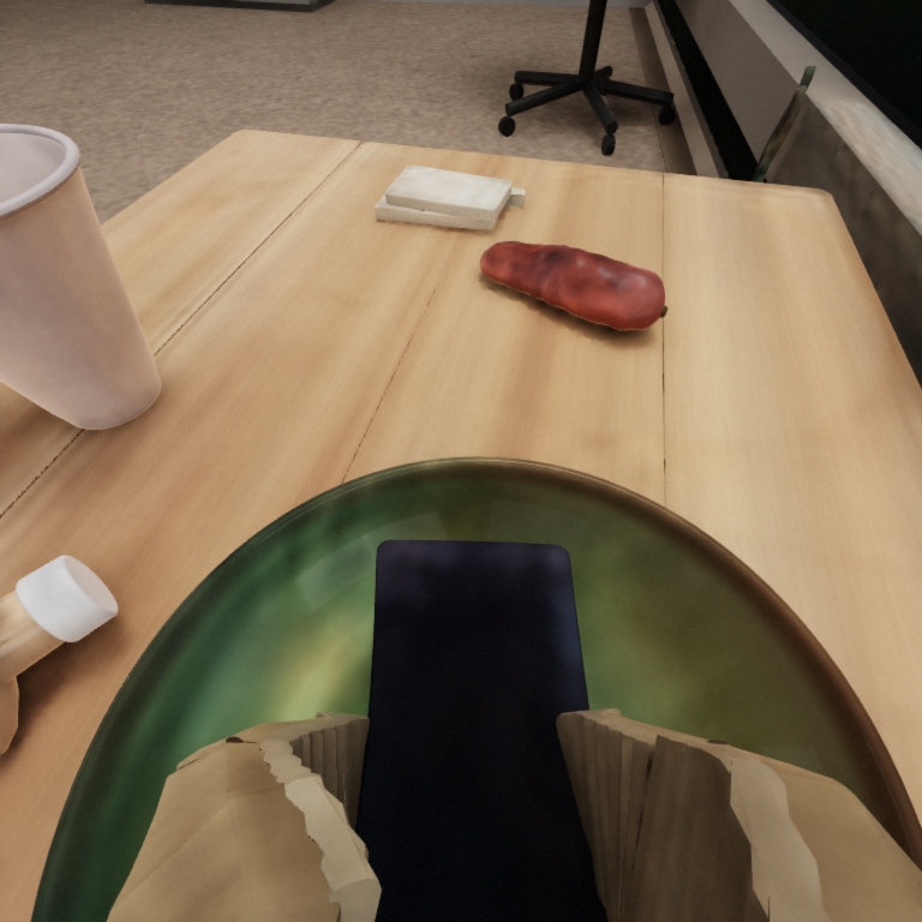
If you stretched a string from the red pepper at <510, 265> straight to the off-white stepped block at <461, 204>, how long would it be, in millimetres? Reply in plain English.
It's about 93 millimeters.
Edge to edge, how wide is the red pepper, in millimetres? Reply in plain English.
I'd say 39 millimeters.
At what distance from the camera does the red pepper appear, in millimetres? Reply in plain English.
About 319 millimeters.
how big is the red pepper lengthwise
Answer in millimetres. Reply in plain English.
129 millimeters or so.
